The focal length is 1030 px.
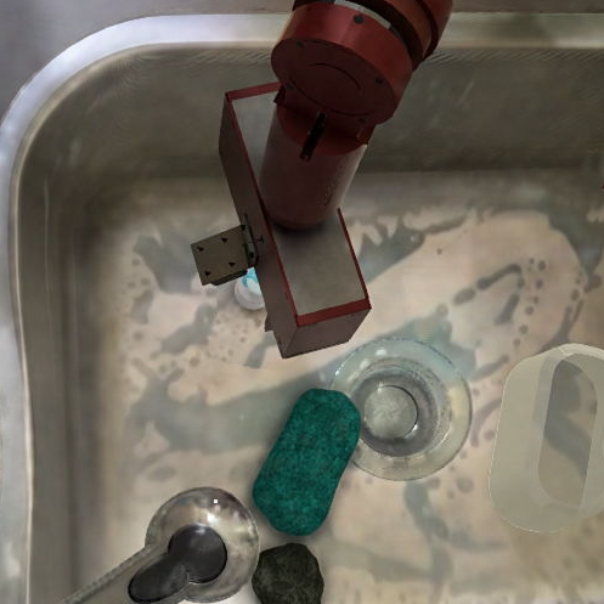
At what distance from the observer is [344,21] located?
412mm

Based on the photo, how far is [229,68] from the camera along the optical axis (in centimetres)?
69.1

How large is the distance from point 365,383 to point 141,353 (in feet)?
0.64

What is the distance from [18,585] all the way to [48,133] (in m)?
0.28

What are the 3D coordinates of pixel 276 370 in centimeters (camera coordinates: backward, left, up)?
(-85.5, 2.1, -5.7)

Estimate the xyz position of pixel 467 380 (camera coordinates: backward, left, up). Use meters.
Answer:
(-0.880, -0.141, -0.068)

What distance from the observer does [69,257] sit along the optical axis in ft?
2.69

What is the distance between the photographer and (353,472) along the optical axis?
0.85 meters

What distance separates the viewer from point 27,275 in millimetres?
652

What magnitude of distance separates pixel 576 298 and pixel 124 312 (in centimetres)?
39.0

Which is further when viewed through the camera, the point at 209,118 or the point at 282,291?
the point at 209,118

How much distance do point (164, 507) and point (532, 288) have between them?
0.51 m

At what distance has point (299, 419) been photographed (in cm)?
82.6

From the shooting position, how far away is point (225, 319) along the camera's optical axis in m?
0.85

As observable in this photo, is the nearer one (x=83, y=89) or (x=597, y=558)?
(x=83, y=89)

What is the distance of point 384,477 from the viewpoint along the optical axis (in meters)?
0.85

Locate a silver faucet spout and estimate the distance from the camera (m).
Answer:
[214, 555], 0.462 m

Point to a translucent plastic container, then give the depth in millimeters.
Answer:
[531, 458], 755 millimeters

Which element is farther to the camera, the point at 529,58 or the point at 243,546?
the point at 529,58
